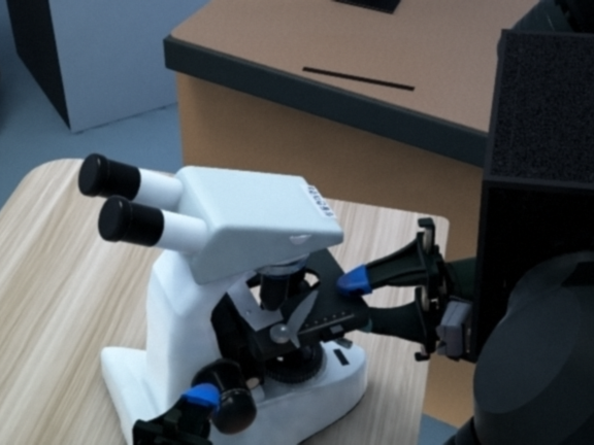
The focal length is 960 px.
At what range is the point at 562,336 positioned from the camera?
42.1 cm

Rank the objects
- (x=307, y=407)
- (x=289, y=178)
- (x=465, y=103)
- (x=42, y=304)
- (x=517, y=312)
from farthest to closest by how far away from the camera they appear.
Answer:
(x=465, y=103) → (x=42, y=304) → (x=307, y=407) → (x=289, y=178) → (x=517, y=312)

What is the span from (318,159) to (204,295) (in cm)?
88.5

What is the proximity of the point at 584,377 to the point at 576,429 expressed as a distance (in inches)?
0.86

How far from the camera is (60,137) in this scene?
2.619 meters

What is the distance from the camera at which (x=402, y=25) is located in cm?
163.4

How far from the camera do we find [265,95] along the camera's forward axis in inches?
61.47

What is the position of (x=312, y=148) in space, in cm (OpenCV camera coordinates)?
(2.8, -12.7, 164.6)

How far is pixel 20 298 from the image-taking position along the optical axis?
3.684ft

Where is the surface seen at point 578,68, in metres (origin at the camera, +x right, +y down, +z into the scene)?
(0.161, -0.088, 0.545)

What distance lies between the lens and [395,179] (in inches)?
62.81

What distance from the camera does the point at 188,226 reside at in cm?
74.0

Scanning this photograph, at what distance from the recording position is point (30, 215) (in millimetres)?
1237

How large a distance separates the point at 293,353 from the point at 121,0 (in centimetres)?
173.8

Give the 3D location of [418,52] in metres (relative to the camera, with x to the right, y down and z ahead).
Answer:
(0.199, -0.280, 1.566)

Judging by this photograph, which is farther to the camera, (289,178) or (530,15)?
(289,178)

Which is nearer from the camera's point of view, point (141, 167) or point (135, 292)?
point (135, 292)

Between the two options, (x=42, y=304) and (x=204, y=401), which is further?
(x=42, y=304)

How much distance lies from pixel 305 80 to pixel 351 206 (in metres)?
0.323

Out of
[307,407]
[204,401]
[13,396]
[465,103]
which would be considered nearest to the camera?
[204,401]

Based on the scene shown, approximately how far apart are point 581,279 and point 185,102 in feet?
4.430

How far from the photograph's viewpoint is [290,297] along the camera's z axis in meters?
0.879

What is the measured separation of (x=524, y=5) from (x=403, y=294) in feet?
2.561
